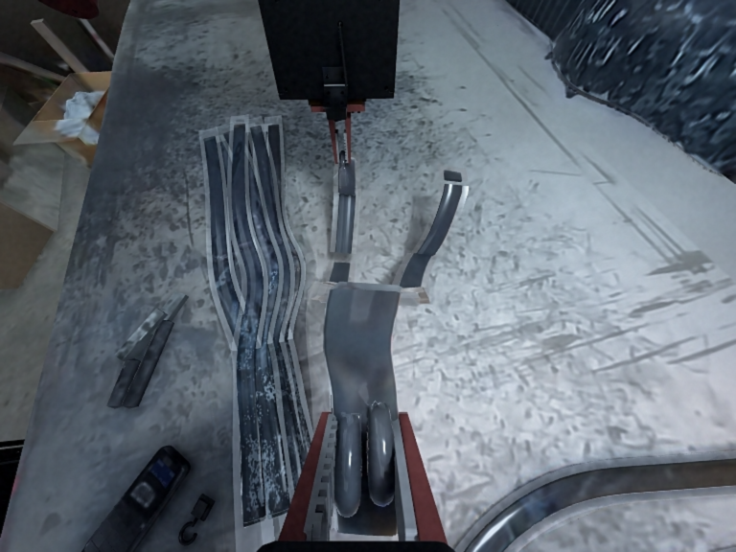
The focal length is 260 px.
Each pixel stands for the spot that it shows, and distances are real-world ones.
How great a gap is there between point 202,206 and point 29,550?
1.604 ft

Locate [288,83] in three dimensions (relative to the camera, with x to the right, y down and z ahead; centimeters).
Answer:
(-9.3, -22.5, 30.0)

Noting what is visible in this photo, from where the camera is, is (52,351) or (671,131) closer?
(52,351)

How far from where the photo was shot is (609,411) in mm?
337

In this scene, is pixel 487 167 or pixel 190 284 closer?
pixel 190 284

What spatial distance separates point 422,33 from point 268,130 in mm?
617

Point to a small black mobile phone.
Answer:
(163, 487)

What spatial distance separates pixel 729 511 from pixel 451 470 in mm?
312

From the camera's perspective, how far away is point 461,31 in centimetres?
79.5

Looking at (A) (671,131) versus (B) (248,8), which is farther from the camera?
(B) (248,8)

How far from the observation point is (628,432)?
1.071ft

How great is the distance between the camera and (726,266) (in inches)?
16.70

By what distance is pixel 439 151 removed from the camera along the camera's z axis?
1.839ft

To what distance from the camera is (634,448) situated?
12.56 inches

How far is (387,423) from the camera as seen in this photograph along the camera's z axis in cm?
9.1

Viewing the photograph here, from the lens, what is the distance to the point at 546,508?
0.289 metres

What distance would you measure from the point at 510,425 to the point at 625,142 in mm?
664

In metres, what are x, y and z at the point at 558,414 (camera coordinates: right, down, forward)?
(0.251, 0.183, 0.337)

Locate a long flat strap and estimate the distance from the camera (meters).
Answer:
(255, 126), 0.589 meters
